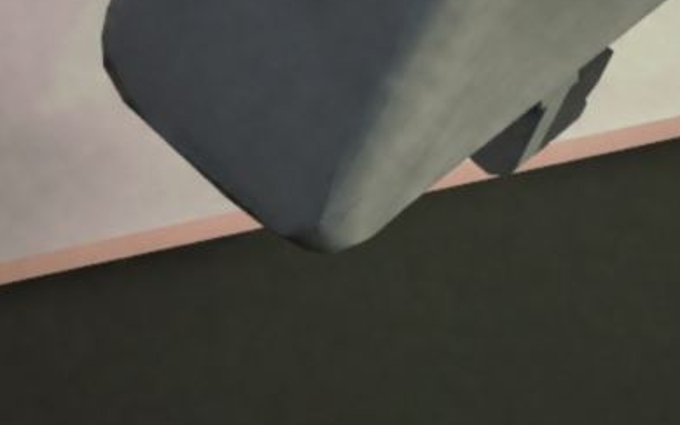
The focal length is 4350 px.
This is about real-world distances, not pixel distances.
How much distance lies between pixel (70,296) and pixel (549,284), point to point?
7.0 centimeters

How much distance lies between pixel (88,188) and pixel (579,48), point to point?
11.6 centimeters

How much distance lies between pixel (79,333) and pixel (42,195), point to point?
1.9 centimeters

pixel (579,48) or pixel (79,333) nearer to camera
pixel (579,48)

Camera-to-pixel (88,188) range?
58.8 centimeters

